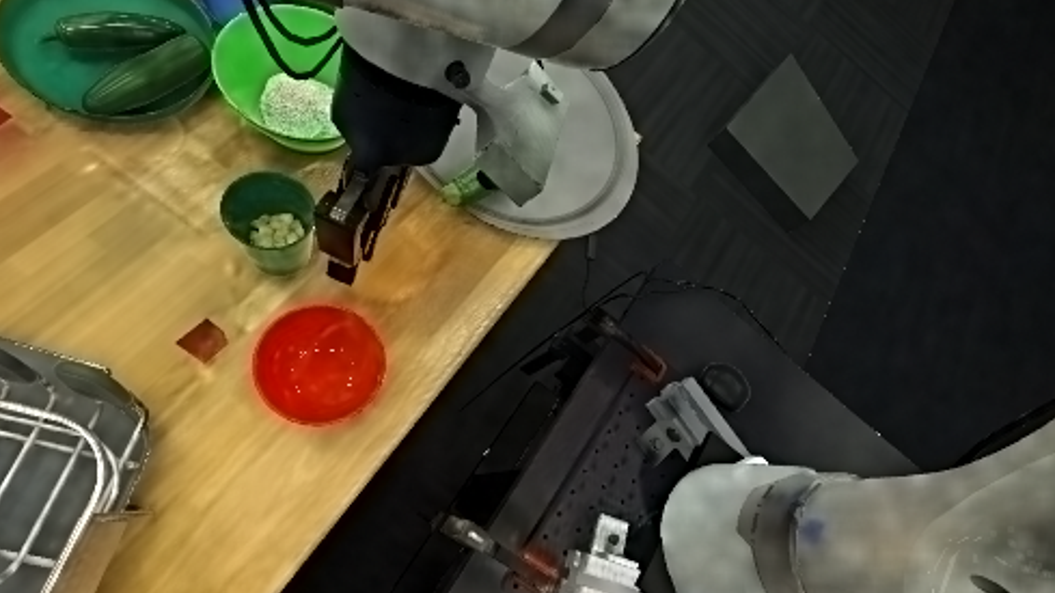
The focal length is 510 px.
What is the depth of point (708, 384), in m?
0.583
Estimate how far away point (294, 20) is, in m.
0.528
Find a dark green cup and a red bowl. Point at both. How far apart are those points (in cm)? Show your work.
Dark green cup: at (275, 201), depth ≈ 48.3 cm
Red bowl: at (322, 352), depth ≈ 49.2 cm
Difference across the image ≈ 15.0 cm
Depth difference = 49.2 − 48.3 = 0.9 cm
Total distance = √(difference across the image² + depth difference²) = √(15.0² + 0.9²) = 15.0 cm
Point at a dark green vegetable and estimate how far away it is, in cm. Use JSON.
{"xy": [152, 83], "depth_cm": 48.8}
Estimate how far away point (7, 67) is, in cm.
46.2
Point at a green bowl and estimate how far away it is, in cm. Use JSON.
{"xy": [240, 61], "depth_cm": 51.3}
